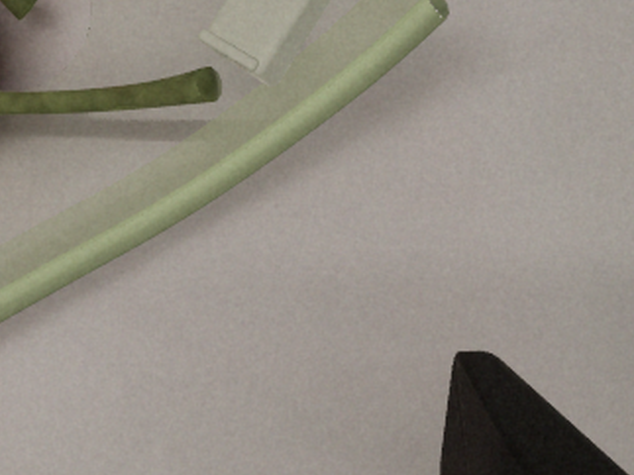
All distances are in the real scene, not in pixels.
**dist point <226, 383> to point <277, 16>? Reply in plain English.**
Roughly 7.6 cm.

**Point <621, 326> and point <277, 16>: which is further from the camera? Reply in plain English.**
Point <621, 326>, it's more distant.

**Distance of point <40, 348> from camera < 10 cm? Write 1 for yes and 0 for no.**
0

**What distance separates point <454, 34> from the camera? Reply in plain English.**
About 25.9 cm from the camera.

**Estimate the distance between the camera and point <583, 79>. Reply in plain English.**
Estimated at 25.9 cm.

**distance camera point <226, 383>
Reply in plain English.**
Roughly 24.0 cm from the viewpoint.

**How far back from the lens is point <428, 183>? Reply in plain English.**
It's 25.1 cm away.

